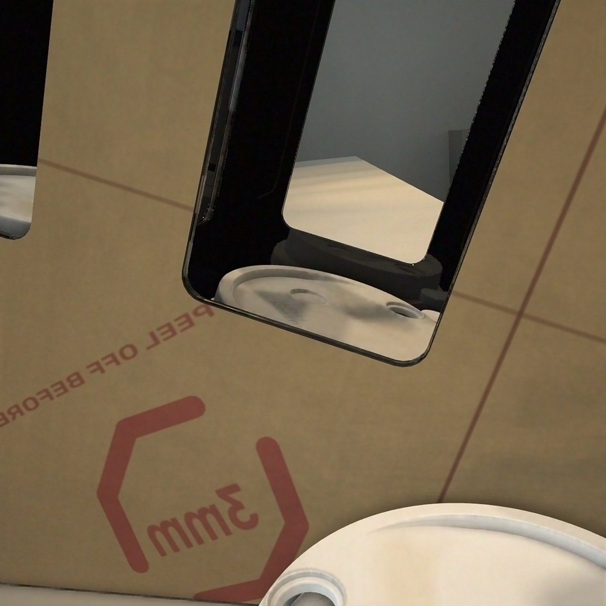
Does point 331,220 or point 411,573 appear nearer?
point 411,573

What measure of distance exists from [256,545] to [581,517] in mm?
84

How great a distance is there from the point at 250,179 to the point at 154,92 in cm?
10.5

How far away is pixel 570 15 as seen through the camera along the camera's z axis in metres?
0.105

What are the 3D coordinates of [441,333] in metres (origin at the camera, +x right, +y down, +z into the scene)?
(0.031, 0.007, 0.128)

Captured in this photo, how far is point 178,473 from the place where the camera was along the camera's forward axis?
0.155 m

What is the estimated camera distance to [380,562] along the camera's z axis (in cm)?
10.8

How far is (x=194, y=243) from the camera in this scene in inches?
7.74

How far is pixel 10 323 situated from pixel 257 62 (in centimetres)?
12.2

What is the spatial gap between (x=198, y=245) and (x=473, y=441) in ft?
0.380

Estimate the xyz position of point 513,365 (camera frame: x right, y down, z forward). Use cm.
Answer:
(4.7, 1.4, 12.7)

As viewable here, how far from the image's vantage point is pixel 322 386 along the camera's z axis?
138mm

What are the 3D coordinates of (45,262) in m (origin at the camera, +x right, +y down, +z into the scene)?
(-0.065, -0.010, 0.143)

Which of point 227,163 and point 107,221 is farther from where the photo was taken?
point 227,163

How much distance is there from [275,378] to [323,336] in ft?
0.052

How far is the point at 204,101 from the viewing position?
12.4cm

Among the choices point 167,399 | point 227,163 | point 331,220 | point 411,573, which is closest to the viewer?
point 411,573

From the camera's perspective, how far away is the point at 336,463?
14.4cm

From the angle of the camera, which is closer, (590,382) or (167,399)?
(590,382)

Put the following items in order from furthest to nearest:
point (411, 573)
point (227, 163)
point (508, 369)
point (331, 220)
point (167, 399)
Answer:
point (331, 220)
point (227, 163)
point (167, 399)
point (508, 369)
point (411, 573)

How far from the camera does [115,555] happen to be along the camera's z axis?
16.8cm

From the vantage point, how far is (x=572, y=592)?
0.327 ft

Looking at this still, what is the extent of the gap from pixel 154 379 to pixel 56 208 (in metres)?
0.049
